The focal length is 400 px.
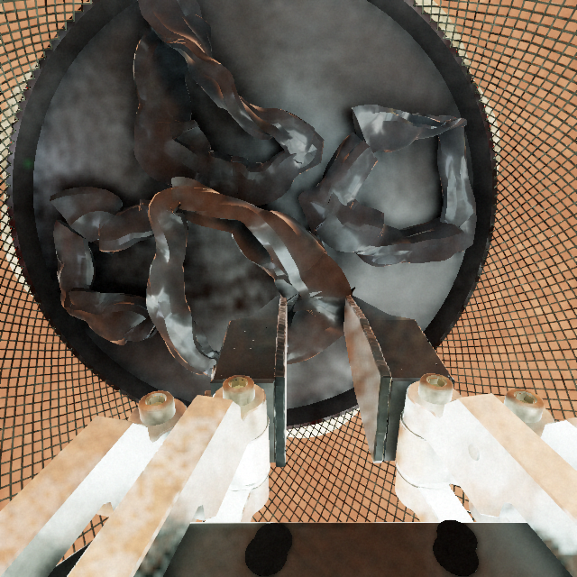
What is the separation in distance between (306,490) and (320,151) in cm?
12.6

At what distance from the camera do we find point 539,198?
0.136 m

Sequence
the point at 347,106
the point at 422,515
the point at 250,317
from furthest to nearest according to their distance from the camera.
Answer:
the point at 347,106 → the point at 250,317 → the point at 422,515

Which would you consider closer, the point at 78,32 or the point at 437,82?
the point at 78,32

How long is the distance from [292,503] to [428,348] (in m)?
0.096

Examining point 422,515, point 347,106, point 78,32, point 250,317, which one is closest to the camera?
point 422,515

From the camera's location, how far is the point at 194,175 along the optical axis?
137mm

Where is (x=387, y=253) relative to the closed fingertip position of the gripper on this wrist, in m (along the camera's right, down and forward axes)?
(0.029, -0.018, 0.017)

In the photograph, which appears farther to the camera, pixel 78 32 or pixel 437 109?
pixel 437 109

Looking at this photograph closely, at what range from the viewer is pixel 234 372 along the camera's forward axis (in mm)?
78

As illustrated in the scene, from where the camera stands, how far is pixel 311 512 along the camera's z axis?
0.145m

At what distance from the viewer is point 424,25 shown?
0.134m

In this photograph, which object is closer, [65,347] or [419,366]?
[419,366]

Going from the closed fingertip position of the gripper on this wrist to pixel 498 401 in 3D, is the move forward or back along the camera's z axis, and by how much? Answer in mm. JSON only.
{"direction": "back", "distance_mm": 79}

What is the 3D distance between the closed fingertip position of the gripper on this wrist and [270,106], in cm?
7.2

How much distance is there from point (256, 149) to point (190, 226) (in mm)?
38

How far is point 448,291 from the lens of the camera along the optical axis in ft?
0.582

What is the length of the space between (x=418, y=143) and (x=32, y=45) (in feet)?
0.426

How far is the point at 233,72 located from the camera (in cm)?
13.9

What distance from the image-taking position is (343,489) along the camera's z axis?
5.92 inches

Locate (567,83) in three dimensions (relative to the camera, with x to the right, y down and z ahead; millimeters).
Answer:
(76, -56, 110)

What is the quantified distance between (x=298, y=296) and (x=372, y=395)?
4.7 centimetres

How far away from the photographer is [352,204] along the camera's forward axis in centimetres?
14.8

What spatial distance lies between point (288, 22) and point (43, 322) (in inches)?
5.41

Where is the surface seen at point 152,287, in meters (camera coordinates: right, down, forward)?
(-0.042, 0.000, 0.125)

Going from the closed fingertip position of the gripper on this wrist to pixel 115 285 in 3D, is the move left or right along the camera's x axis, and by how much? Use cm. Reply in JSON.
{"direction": "left", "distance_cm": 7.7}

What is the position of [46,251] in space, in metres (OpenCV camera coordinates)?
(-0.091, -0.014, 0.151)
